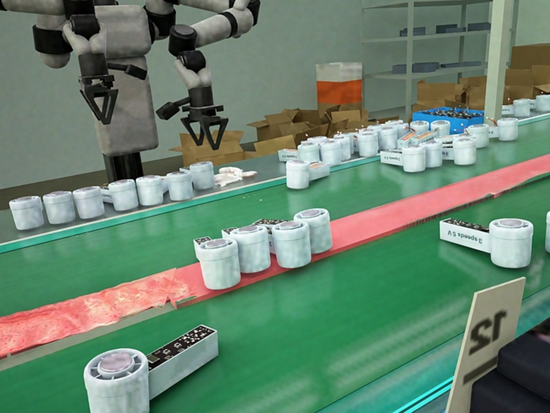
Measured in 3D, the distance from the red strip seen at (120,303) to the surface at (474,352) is 19.4 in.
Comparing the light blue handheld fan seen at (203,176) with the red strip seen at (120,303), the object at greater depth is the light blue handheld fan.
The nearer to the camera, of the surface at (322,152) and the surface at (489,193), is the surface at (489,193).
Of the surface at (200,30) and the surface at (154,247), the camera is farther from the surface at (200,30).
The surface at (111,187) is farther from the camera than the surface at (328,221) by 11.3 in.
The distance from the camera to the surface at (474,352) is 12.2 in.
